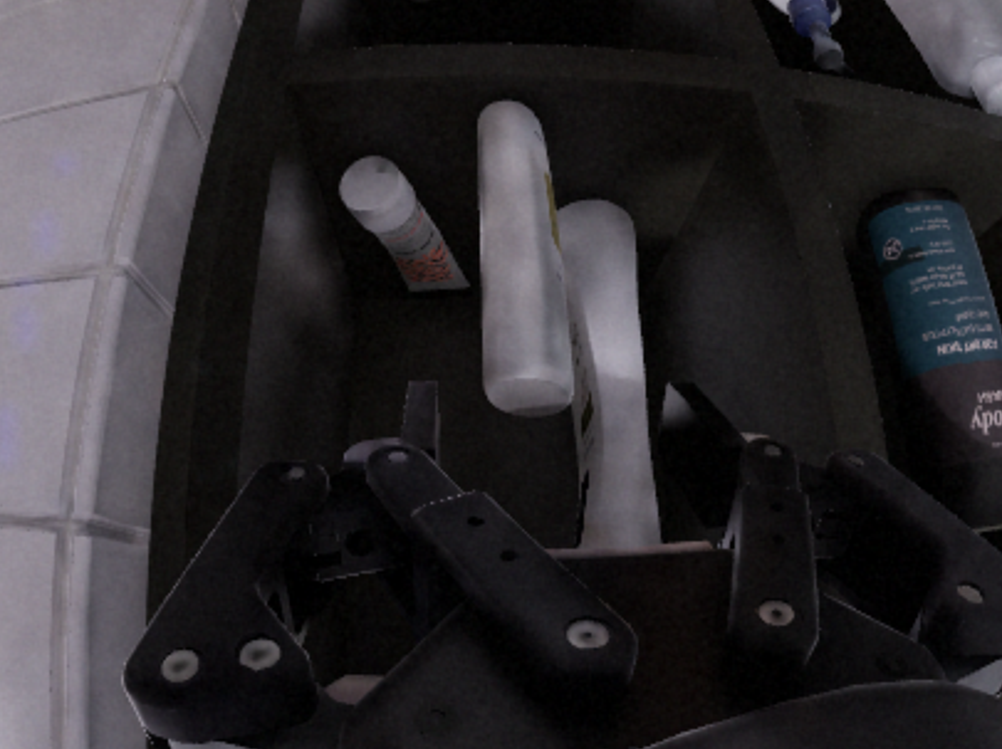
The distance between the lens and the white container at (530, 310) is 8.4 in.
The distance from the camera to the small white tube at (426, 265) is 13.2 in.
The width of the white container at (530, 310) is 1.1 in.
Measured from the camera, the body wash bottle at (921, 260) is 10.3 in away.
